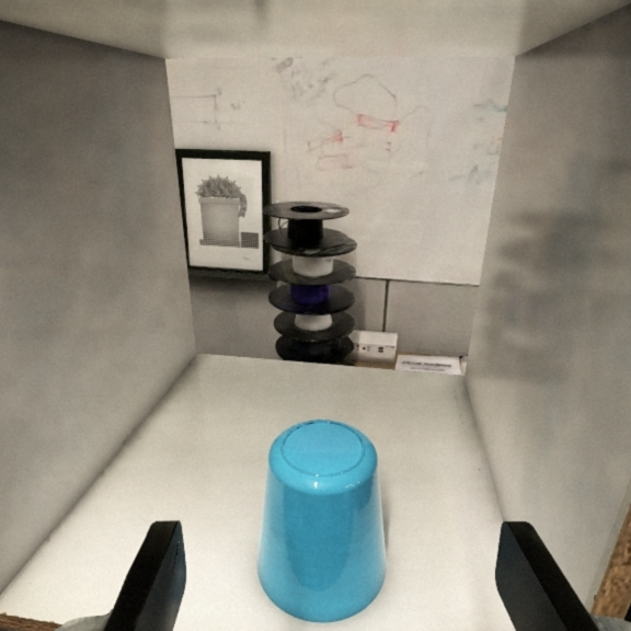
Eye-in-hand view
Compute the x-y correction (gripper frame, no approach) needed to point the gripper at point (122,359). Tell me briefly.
Move 15.6 cm left and 4.3 cm down.
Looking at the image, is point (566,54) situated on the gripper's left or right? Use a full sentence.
From the hand's current position, point (566,54) is to the right.
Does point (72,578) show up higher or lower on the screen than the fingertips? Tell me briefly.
In the picture, point (72,578) appears lower than the fingertips.
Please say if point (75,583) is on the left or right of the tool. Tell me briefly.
In this image, point (75,583) sits on the gripper's left.
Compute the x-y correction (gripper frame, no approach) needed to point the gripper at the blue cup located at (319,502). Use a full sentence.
It's 0.5 cm left and 5.5 cm down in the gripper's frame.
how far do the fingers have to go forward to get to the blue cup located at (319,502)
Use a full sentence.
The approach-axis offset between the TCP and the blue cup located at (319,502) is 7.4 cm.
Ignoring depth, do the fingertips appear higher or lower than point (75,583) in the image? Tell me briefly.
The fingertips are higher in the image.
